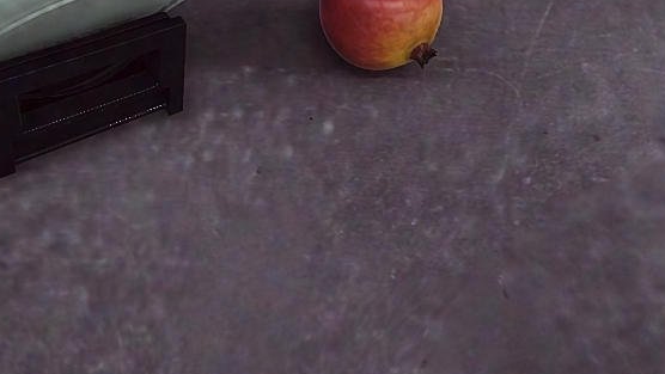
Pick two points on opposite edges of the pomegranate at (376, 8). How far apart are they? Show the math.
True size ≈ 7.8 cm
Endpoints: (319, 8), (442, 8)
Apparent size = 442 − 319 = 123 px
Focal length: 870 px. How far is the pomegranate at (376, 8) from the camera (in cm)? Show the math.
Depth = focal length × true size ÷ apparent size = 870 × 7.8 ÷ 123 = 55.2 cm
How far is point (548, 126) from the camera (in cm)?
57.8
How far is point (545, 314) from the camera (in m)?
0.492
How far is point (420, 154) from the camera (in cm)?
54.7
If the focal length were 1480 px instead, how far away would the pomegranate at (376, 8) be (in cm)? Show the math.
Depth = focal length × true size ÷ apparent size = 1480 × 7.8 ÷ 123 = 93.9 cm
